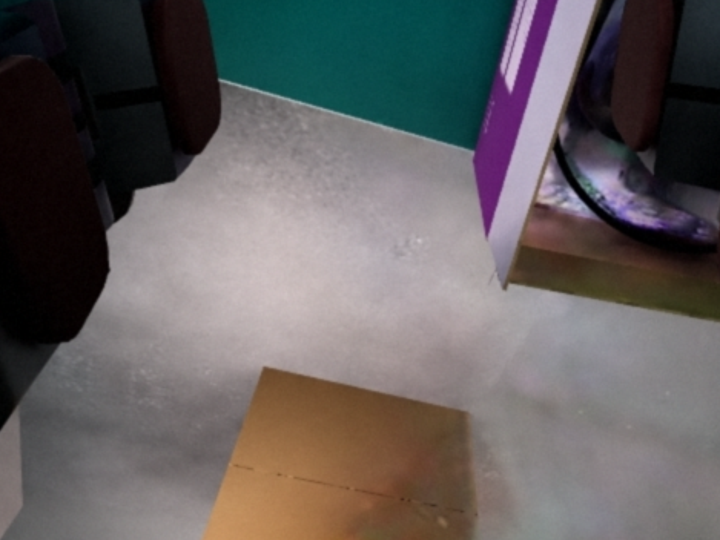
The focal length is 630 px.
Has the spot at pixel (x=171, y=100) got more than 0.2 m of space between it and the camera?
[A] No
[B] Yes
[A] No
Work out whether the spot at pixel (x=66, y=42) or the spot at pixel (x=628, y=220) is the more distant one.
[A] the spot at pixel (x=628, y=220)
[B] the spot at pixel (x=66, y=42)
[A] the spot at pixel (x=628, y=220)
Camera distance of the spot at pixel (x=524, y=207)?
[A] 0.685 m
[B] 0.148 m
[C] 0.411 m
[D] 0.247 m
[D] 0.247 m
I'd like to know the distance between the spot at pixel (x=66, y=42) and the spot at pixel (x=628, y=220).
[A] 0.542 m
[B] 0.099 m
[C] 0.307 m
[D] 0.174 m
[C] 0.307 m
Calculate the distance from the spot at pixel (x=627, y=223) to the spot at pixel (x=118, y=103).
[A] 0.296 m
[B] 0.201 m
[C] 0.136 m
[A] 0.296 m
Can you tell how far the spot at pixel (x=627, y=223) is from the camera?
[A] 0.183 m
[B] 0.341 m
[B] 0.341 m
